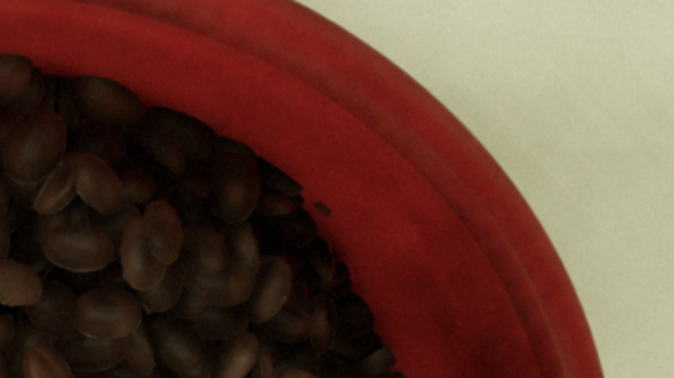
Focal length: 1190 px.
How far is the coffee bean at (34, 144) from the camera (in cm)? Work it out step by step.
Actual size ≈ 1.0 cm
Edges: (20, 182), (49, 110)
Size in pixels = √((49 - 20)² + (182 - 110)²) = 78 px
Distance from the camera = focal length × actual size / size in pixels = 1190 × 1.0 / 78 = 15.3 cm
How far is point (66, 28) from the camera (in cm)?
14.5
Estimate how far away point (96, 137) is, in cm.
16.3
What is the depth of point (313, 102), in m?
0.14
